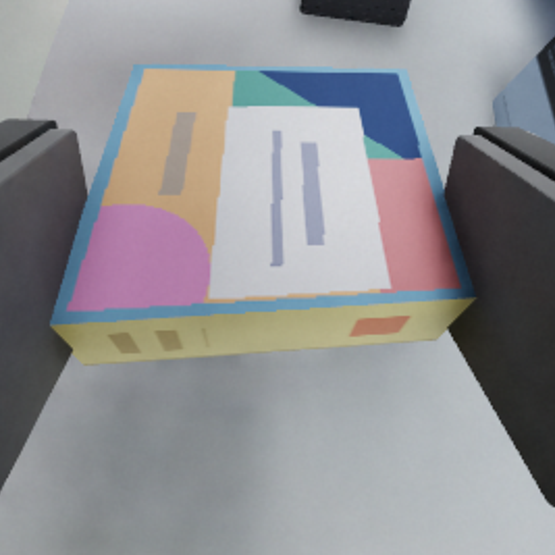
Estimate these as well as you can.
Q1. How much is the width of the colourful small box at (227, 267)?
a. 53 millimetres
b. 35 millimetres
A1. a

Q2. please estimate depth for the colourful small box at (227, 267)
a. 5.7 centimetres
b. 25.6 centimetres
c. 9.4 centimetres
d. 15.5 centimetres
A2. a

